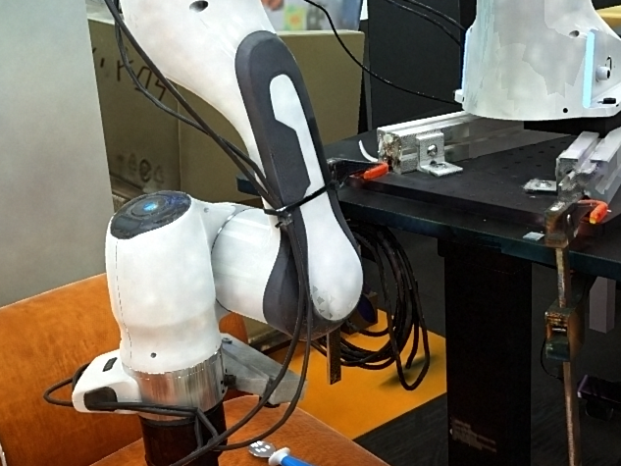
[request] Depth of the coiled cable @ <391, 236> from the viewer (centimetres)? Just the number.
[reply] 94.8
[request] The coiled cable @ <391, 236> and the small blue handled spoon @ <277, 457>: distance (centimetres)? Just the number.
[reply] 28.4
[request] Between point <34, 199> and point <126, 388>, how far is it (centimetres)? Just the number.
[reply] 54.6
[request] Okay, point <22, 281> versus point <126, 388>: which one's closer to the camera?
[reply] point <126, 388>
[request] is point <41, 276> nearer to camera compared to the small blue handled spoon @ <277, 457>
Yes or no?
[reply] No
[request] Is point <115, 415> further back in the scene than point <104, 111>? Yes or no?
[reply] No
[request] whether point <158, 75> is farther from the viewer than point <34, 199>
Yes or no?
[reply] No
